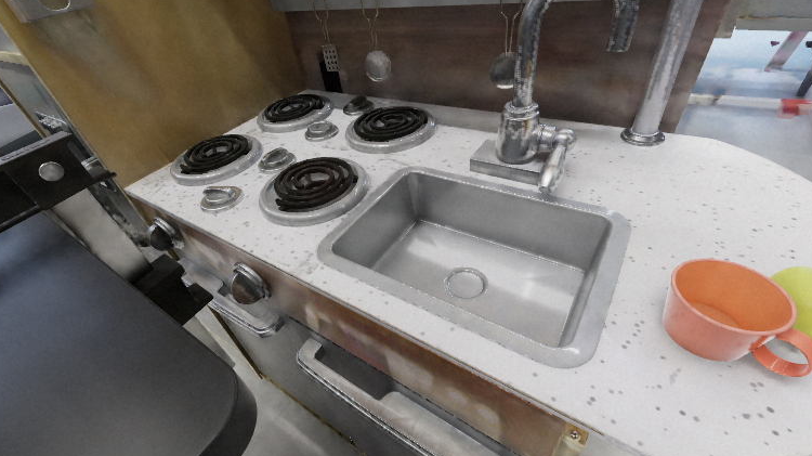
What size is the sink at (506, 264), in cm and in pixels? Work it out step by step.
True span ≈ 25.1 cm
Edge pixels: (347, 216), (612, 297)
Span in pixels = sqrt((612 - 347)^2 + (297 - 216)^2) = 277 px
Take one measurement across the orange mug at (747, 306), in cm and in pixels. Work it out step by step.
True span ≈ 5.6 cm
Edge pixels: (737, 359), (755, 271)
Span in pixels = sqrt((755 - 737)^2 + (359 - 271)^2) = 90 px
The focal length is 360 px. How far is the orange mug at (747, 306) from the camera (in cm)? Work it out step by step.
Depth = focal length * true span / span in pixels = 360 * 5.6 / 90 = 22.4 cm
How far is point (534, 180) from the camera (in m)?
0.391
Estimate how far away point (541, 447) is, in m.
0.263
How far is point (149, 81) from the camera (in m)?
0.517
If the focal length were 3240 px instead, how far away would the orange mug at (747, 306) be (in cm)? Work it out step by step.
Depth = focal length * true span / span in pixels = 3240 * 5.6 / 90 = 201.6 cm
